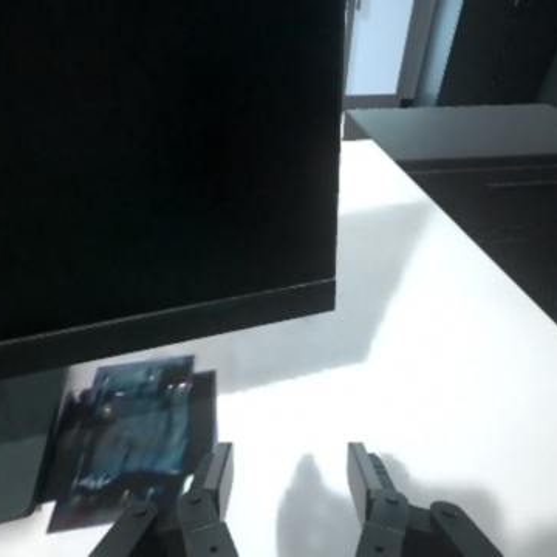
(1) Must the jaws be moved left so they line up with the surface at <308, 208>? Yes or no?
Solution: No
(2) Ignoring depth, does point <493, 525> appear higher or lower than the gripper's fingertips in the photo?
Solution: Lower
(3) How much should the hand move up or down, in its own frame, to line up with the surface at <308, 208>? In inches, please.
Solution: Up: 5.1 in
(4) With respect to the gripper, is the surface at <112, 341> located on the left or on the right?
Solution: Left
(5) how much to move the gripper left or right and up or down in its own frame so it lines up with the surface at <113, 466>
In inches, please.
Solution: Left: 5.9 in and down: 3.3 in
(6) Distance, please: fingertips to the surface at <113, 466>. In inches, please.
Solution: 8.3 in
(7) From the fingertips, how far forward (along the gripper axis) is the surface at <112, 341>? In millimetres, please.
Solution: 43 mm
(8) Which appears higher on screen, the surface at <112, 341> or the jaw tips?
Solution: The surface at <112, 341>
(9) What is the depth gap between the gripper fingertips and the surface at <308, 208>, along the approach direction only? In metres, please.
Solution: 0.043 m
